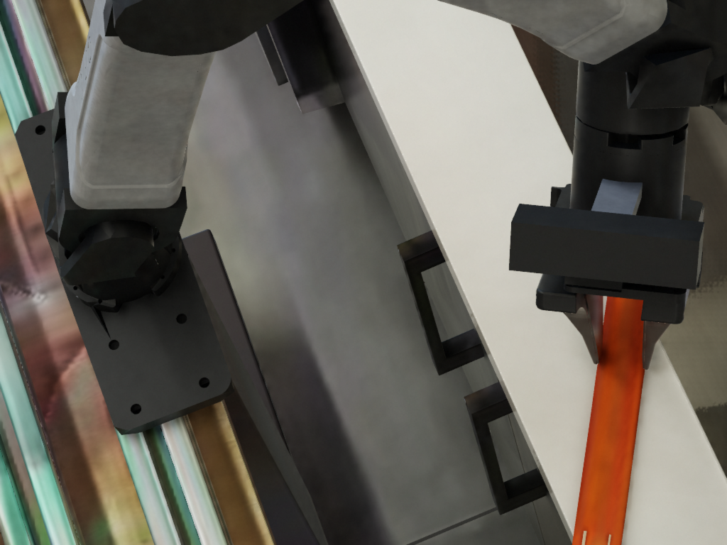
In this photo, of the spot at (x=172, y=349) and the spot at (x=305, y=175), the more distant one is the spot at (x=305, y=175).
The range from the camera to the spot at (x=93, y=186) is 1.36 m.
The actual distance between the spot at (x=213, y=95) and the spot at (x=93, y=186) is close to 1.18 m.
